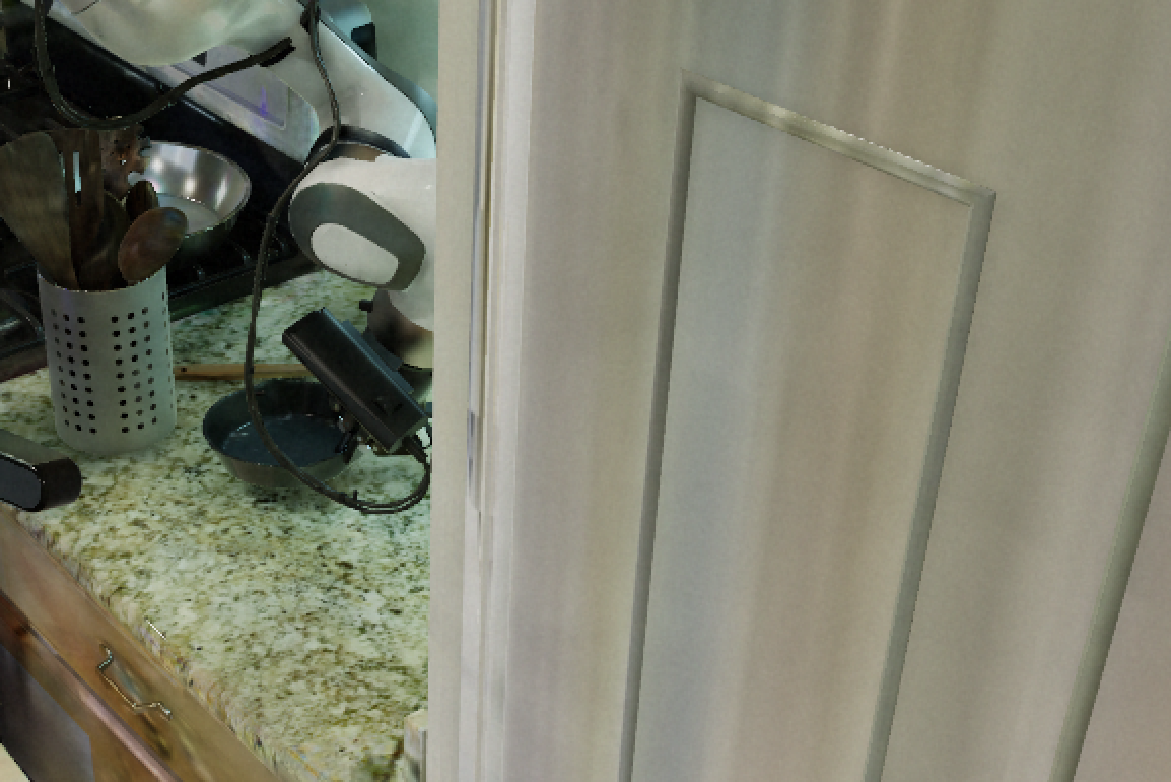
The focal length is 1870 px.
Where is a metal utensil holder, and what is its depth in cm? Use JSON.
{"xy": [155, 346], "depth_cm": 174.8}
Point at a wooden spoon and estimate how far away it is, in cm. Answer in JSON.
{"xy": [147, 240], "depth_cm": 166.9}
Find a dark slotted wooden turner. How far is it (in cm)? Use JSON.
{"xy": [82, 139], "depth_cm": 169.6}
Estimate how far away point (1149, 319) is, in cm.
69.4
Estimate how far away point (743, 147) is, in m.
0.819
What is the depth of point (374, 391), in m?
1.497
